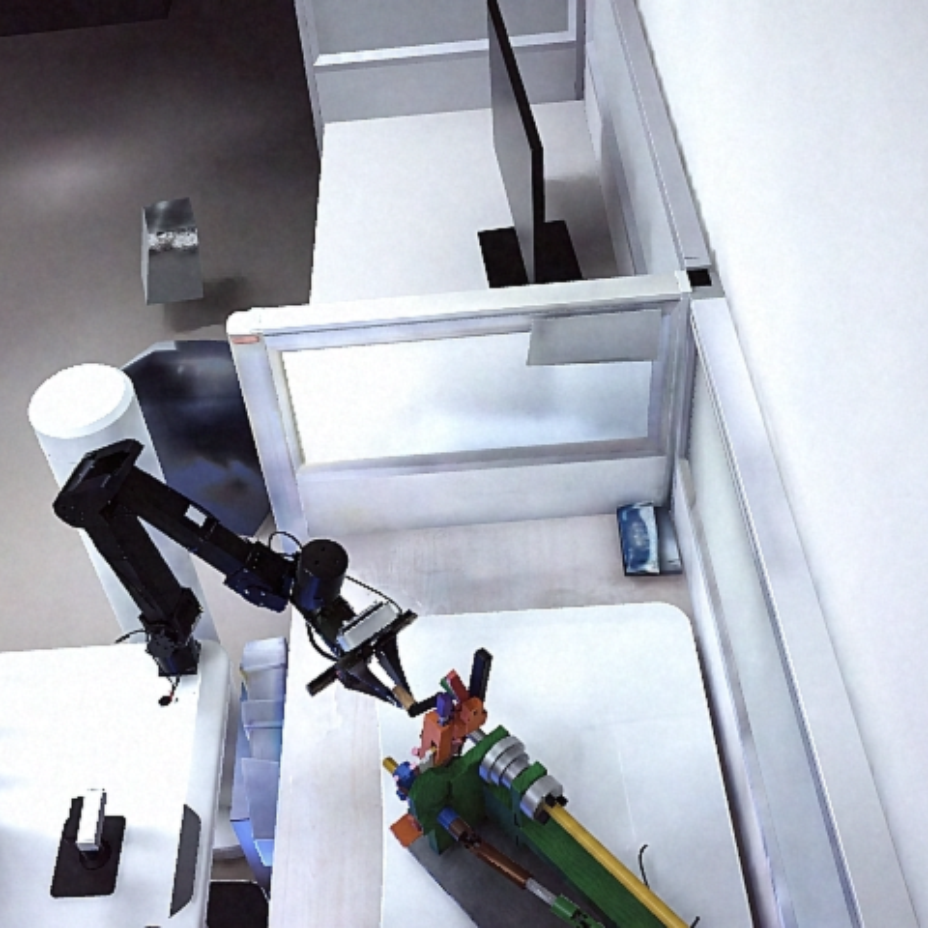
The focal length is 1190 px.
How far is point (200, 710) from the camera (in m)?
1.69
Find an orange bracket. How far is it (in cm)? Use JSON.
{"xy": [435, 735], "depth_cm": 132.5}
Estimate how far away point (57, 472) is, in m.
1.72
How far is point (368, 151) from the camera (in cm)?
269.4
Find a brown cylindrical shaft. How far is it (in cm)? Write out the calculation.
Position in the image: (495, 859)
Edge pixels: (451, 823), (525, 881)
Apparent span = sqrt((525 - 451)**2 + (881 - 823)**2) = 94 px
Physical span ~ 10.7 cm
Depth = focal length * physical span / apparent span = 1190 * 10.7 / 94 = 135.5 cm
